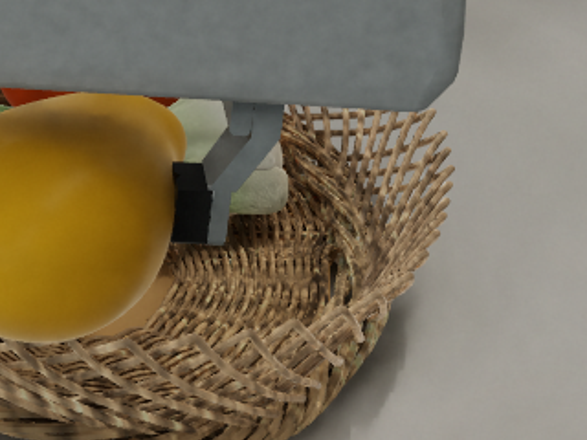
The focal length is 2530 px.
- how far away is point (164,272) from the yellow mango seen at (68,187)
Answer in m.
- 0.288 metres
- At what distance from the camera does the yellow mango seen at (68,187) appear (m)?
- 0.632 metres
- how far apart point (46,439) and point (538,68)
Answer in m.
- 0.419 metres
